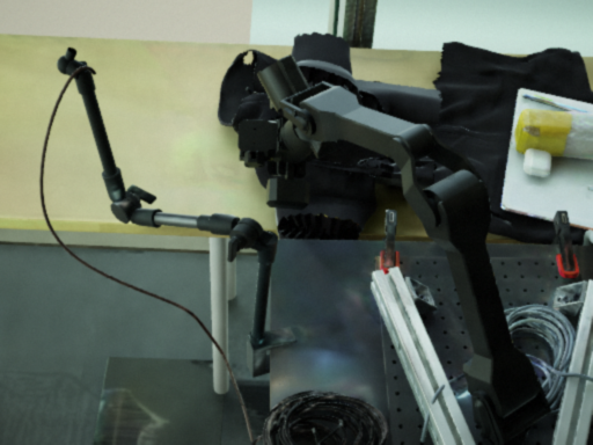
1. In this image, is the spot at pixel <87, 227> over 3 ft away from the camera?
Yes
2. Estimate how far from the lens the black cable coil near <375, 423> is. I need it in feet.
4.6
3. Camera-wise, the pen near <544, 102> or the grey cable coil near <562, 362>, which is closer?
grey cable coil
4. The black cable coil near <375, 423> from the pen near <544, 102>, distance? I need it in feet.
2.5
